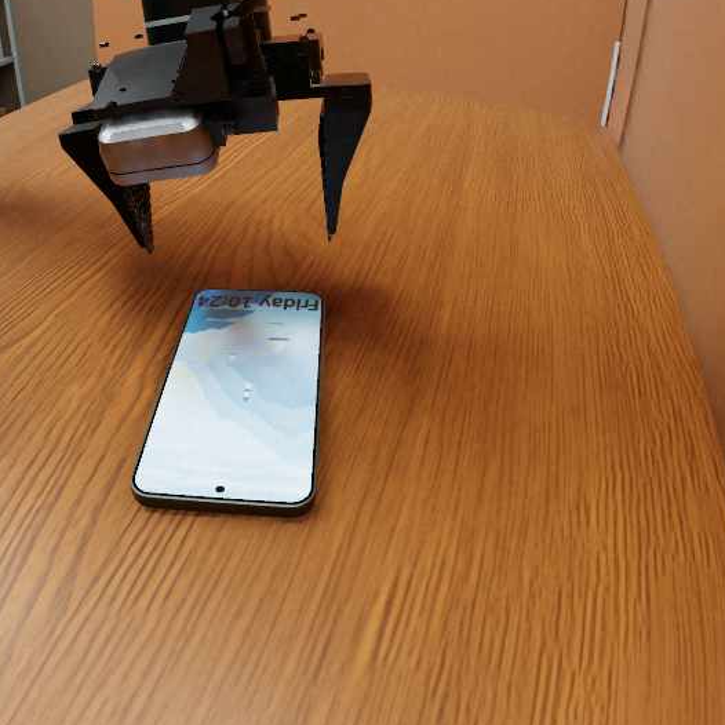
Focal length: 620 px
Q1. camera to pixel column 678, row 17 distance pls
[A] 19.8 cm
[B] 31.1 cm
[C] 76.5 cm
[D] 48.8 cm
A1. D

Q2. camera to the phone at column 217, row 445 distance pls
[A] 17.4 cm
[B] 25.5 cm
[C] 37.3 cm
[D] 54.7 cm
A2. B

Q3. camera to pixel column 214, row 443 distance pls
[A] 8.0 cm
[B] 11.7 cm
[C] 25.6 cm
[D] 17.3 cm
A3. C

